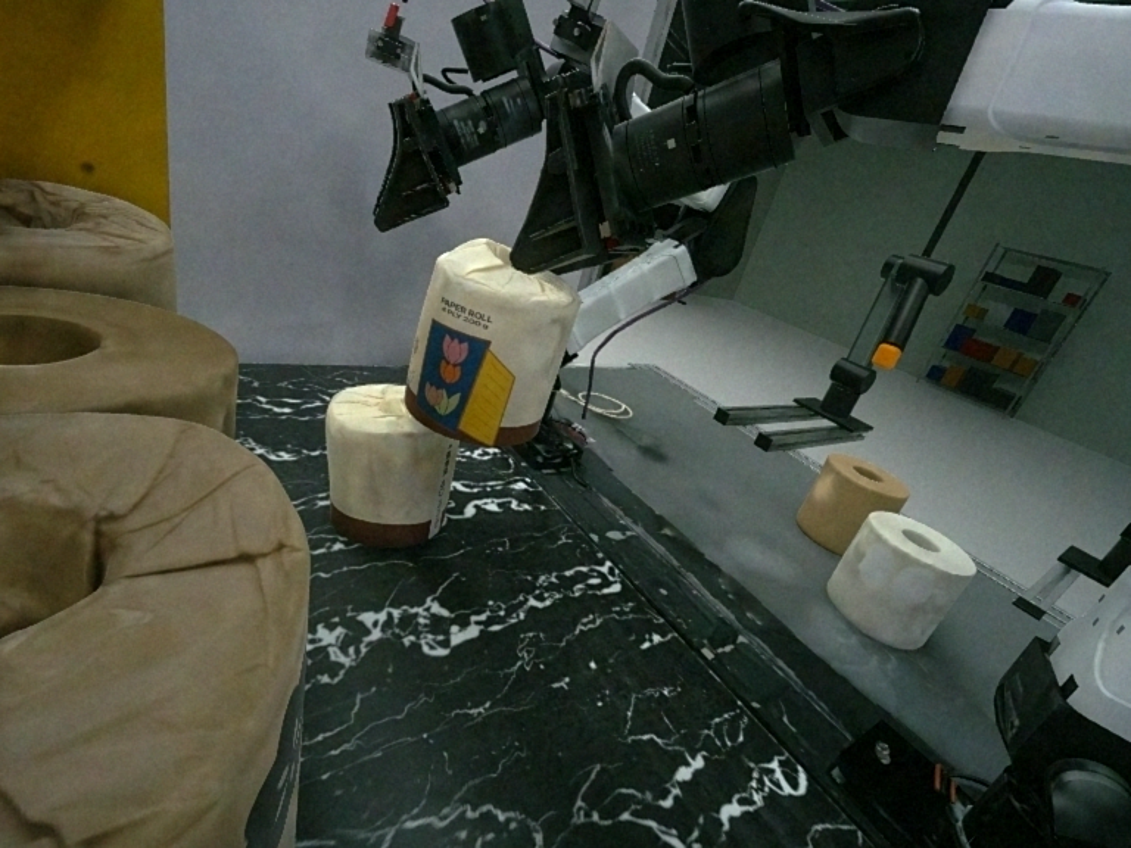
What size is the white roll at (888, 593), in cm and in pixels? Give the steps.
Real size ≈ 14.0 cm
Endpoints: (863, 632), (932, 529)
Size in the image = √((932 − 863)² + (632 − 529)²) = 124 px
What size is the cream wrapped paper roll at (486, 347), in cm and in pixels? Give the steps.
Real size ≈ 12.7 cm
Endpoints: (456, 440), (513, 267)
Size in the image = √((513 − 456)² + (440 − 267)²) = 182 px
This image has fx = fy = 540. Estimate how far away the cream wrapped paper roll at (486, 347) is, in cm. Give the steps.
Depth = focal length × real size ÷ size in the image = 540 × 12.7 ÷ 182 = 37.7 cm
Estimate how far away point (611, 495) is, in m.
0.676
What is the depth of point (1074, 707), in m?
0.283
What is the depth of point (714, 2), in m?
0.302
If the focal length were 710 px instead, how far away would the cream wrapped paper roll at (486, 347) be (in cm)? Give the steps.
Depth = focal length × real size ÷ size in the image = 710 × 12.7 ÷ 182 = 49.5 cm
